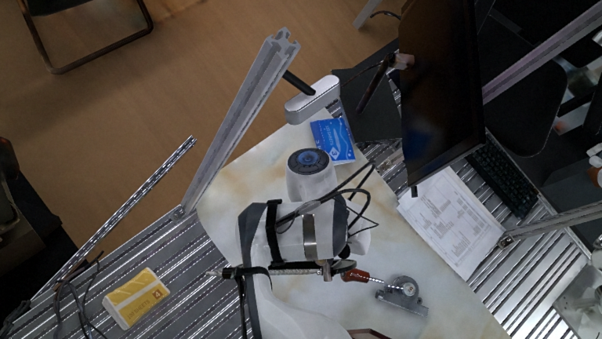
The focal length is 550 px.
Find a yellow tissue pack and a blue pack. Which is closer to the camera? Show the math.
Yellow tissue pack: pixel (128, 298), depth ~ 124.2 cm
Blue pack: pixel (335, 138), depth ~ 152.0 cm
Compare the depths: 124.2 < 152.0
Closer to the camera: yellow tissue pack
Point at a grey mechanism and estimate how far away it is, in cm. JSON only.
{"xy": [407, 293], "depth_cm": 146.5}
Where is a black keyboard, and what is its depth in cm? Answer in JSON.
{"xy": [507, 174], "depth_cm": 169.6}
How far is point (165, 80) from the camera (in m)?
2.280
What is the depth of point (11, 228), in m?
1.637
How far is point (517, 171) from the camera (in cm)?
172.1
